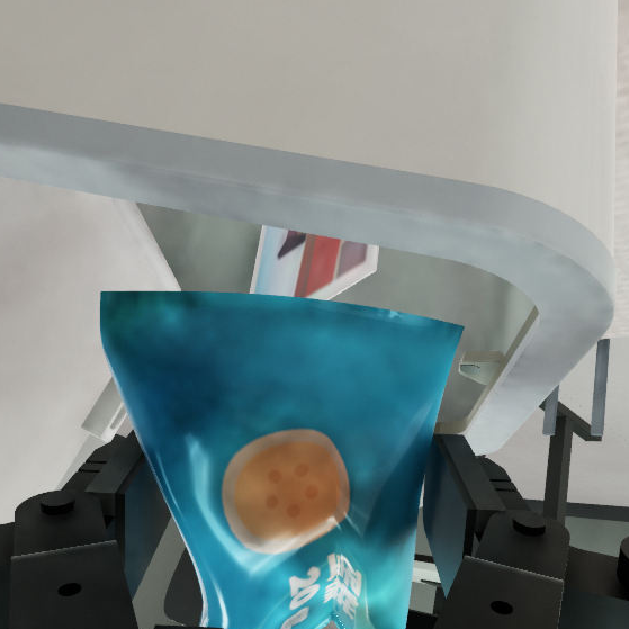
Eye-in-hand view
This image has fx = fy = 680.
the blue packet @ (273,434) distance from viewpoint	12.0 centimeters
viewer distance to the point at (538,266)	9.8 centimeters
depth of the point at (89,242)	17.2 centimeters
measured depth of the point at (509,604)	7.6 centimeters
